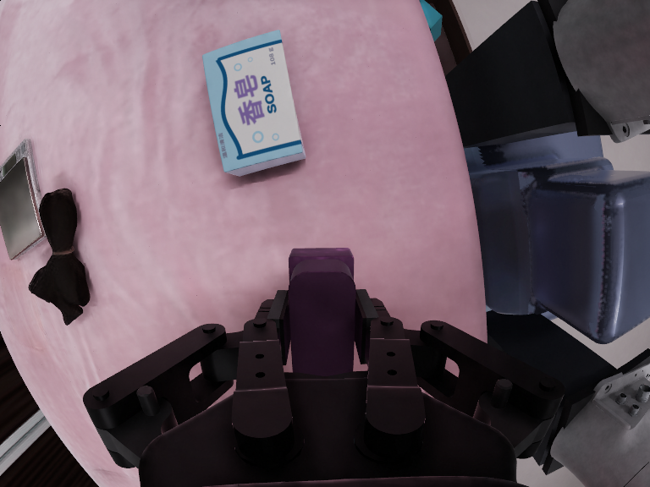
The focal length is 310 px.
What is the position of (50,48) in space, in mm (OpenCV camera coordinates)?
(-336, -239, 208)

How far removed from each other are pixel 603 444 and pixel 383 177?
0.435 metres

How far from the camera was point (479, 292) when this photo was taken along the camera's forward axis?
254 mm

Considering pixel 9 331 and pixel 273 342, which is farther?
pixel 9 331

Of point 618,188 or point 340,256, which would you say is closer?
point 340,256

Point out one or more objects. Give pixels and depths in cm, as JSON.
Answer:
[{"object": "purple block", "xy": [312, 299], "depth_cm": 12.6}]

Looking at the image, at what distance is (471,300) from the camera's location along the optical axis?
0.255 metres

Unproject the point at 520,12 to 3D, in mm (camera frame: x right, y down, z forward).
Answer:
(219, -258, 221)

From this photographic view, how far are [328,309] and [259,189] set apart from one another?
14.4cm

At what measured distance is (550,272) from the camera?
356 millimetres

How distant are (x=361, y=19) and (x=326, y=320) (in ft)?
0.790

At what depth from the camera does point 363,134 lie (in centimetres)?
23.0

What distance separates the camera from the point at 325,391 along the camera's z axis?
7.3 cm

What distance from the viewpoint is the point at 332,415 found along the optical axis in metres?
0.063

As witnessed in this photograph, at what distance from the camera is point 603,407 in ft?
0.791

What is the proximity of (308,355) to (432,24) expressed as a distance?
73.2 centimetres

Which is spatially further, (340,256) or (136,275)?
(136,275)

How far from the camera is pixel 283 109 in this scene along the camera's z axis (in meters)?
0.195
